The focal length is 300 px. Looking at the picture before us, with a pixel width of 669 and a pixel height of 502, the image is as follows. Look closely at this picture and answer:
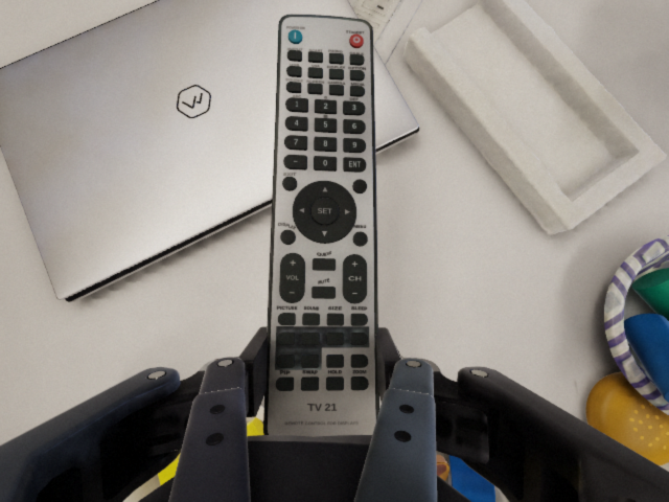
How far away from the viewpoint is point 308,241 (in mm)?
134

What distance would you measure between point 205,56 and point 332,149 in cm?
22.0

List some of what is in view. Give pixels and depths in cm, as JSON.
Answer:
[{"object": "white tray", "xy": [541, 130], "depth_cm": 27.5}, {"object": "remote control", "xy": [327, 279], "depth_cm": 13.2}]

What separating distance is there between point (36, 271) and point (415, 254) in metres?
0.34

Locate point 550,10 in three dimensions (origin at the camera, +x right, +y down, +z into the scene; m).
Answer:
(0.224, -0.249, 0.306)

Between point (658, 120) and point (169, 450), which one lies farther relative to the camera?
point (658, 120)

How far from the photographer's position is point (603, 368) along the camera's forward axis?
0.26 m

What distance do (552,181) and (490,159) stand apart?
0.175 ft

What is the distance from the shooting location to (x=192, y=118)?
26.5cm

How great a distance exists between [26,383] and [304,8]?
0.42m

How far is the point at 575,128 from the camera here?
276 mm

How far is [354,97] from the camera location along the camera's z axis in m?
0.15

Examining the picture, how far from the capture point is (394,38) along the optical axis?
30.1 cm

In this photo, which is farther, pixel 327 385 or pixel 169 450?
pixel 327 385

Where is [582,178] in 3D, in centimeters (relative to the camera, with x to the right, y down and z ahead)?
(22.5, -6.6, 26.8)

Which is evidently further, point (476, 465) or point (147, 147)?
point (147, 147)

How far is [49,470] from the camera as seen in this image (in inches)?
2.35

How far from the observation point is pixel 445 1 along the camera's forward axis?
308mm
